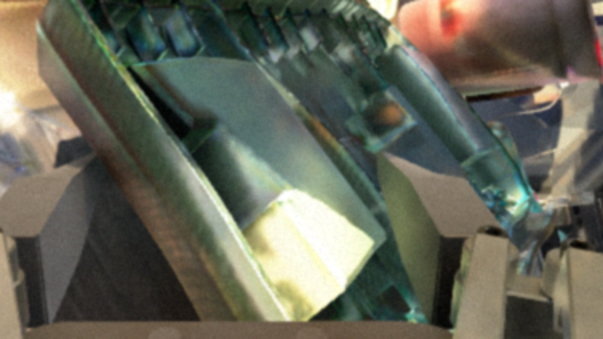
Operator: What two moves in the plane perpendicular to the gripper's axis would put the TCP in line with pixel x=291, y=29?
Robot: You'd move 2.3 centimeters right and 1.1 centimeters up.
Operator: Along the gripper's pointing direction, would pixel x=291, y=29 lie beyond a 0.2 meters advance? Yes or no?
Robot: no
